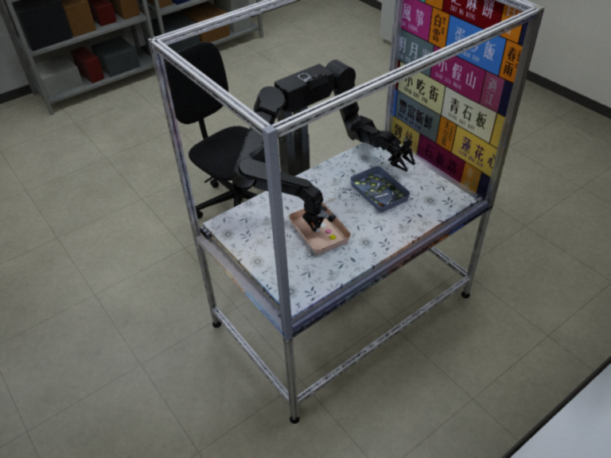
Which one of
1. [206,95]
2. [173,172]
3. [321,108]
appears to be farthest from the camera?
[173,172]

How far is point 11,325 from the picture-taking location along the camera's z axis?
3239 millimetres

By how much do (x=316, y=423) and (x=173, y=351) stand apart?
863 millimetres

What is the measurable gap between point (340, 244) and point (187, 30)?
1.080m

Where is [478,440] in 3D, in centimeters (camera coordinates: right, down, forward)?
(79.8, 97.8, 268.8)

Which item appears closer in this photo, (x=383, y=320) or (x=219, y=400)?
(x=219, y=400)

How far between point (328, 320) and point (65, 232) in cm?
183.4

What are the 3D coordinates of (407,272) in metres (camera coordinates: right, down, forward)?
(0.603, 0.256, 3.439)

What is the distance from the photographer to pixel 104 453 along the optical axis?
2.695 metres

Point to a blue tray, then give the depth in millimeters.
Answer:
(362, 190), 2777 millimeters

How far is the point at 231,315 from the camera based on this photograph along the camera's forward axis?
324.8cm

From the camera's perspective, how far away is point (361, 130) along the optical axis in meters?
2.907

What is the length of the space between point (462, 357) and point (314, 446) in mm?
900

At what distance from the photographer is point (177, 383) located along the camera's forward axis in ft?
9.670

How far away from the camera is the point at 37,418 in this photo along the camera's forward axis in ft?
9.287

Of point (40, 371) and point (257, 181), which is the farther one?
point (40, 371)

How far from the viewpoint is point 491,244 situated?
3583 millimetres

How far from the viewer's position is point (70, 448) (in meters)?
2.719
